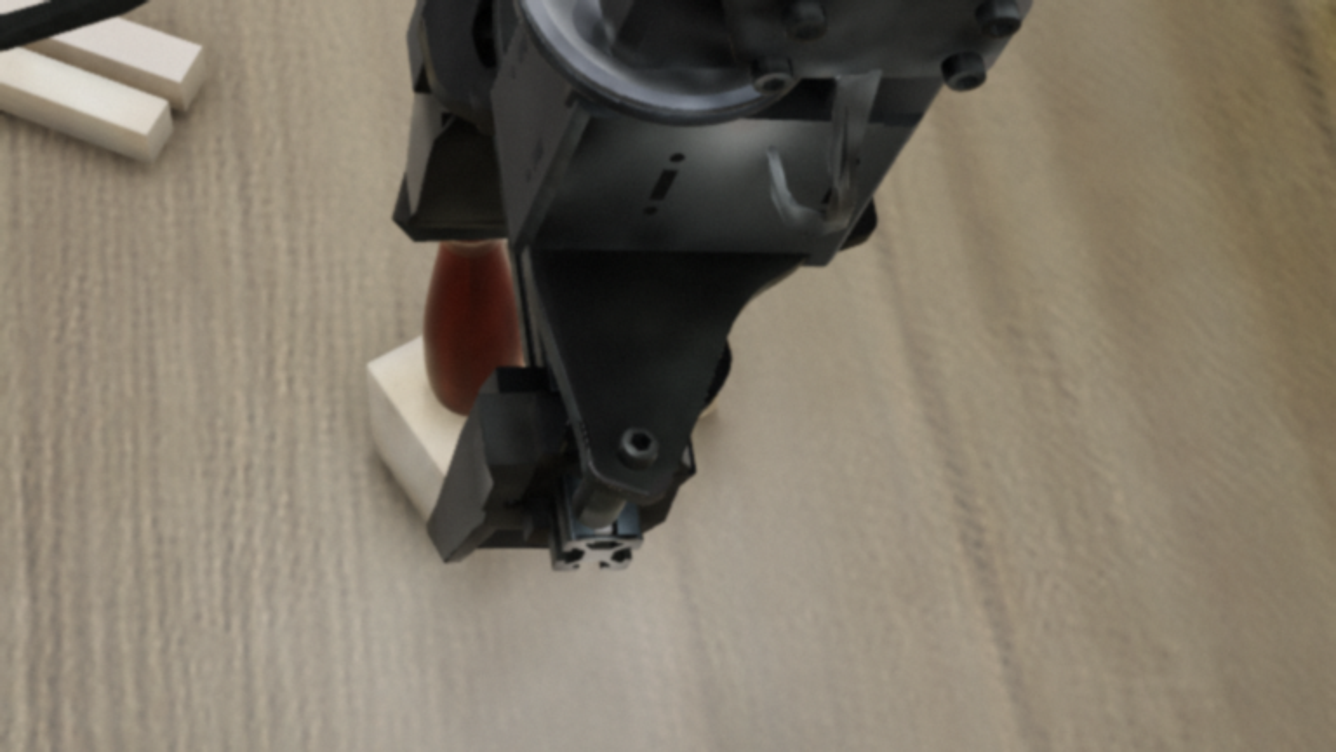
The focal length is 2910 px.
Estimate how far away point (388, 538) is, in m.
0.564
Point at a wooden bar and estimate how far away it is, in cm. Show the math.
Pixel: (54, 101)
Edges: (70, 135), (93, 73)
Size in pixels = sqrt((93 - 70)^2 + (135 - 73)^2) = 66 px
Physical size ≈ 1.4 cm
Depth = focal length * physical size / size in pixels = 2910 * 1.4 / 66 = 61.7 cm
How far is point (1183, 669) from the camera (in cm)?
55.6
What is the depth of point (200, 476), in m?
0.570
